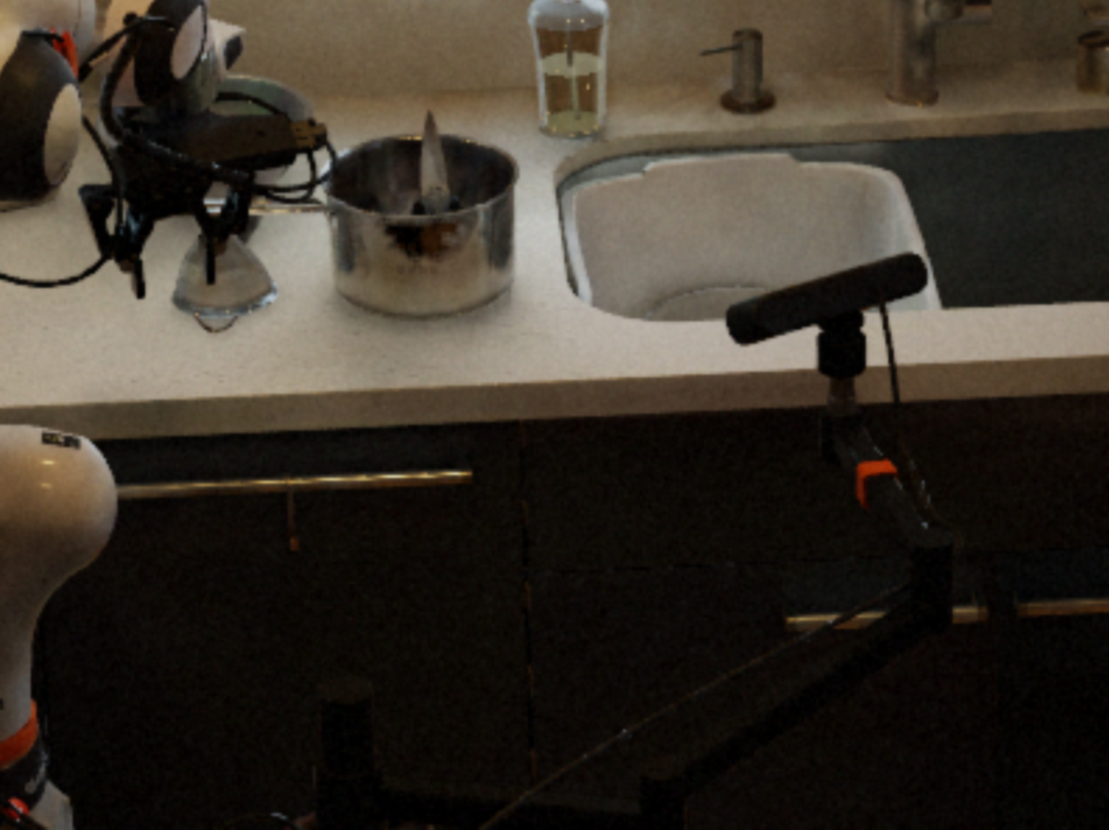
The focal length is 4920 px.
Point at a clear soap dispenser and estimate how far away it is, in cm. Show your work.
Position in the image: (574, 48)
Endpoints: (528, 33), (608, 42)
Apparent size = √((608 - 528)² + (42 - 33)²) = 81 px
Physical size ≈ 7.4 cm
Distance from the camera = focal length · physical size / apparent size = 4920 · 7.4 / 81 = 449.5 cm
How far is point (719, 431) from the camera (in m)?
4.140
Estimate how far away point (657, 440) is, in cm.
414.4
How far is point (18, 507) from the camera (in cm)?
343.6
